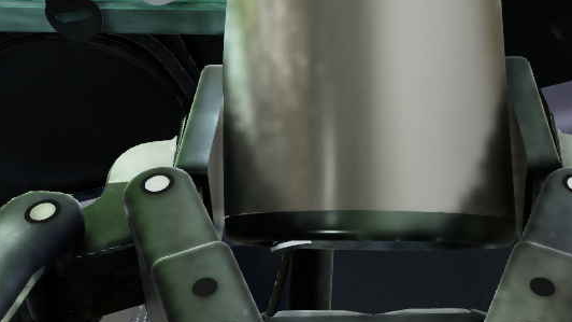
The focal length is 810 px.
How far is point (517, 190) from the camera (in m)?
0.162
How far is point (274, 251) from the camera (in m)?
0.185
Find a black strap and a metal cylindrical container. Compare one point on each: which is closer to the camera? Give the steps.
Black strap: pixel (82, 29), depth ≈ 30.4 cm
Metal cylindrical container: pixel (324, 33), depth ≈ 15.0 cm
Comparison: 15.0 < 30.4
Closer to the camera: metal cylindrical container
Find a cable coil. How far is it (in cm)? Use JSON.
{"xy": [179, 73], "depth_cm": 37.3}
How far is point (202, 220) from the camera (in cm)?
13.3
